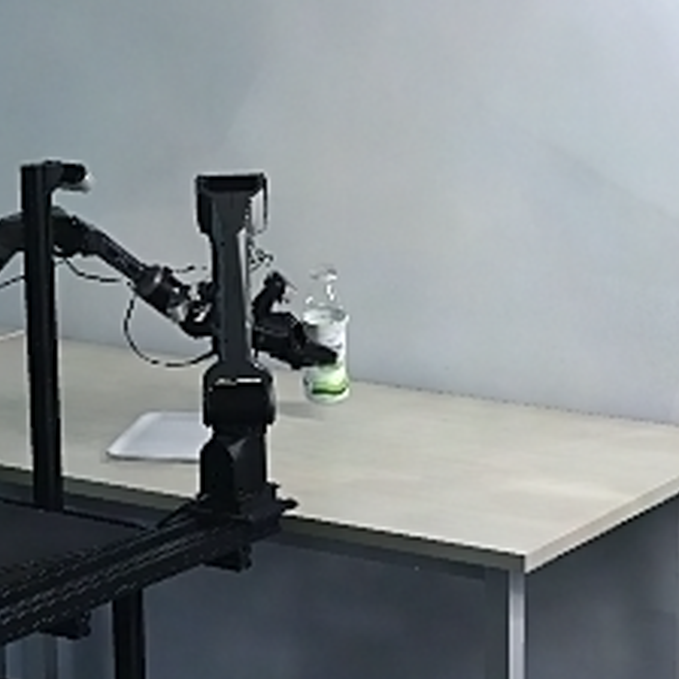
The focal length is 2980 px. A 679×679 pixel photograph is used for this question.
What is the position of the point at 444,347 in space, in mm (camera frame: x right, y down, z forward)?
(167, 12, 4763)

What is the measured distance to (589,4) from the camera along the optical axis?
14.766 ft

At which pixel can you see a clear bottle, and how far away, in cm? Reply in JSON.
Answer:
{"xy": [328, 380], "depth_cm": 459.9}

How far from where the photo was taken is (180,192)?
4990 millimetres

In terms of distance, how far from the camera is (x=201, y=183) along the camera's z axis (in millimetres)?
4058

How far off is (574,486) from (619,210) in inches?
20.27

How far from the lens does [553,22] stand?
4.541 metres

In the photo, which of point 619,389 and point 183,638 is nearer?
point 619,389

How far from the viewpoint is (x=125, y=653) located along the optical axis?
3980 millimetres

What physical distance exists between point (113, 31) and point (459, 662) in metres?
1.195

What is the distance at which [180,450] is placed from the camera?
4.444 meters

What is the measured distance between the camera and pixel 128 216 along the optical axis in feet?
16.601

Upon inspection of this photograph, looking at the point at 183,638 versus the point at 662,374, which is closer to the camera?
the point at 662,374

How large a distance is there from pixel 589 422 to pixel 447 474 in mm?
366

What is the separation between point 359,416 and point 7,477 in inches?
22.92

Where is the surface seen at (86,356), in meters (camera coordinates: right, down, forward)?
(-0.429, 0.028, 5.064)

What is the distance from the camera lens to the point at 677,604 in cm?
452.6
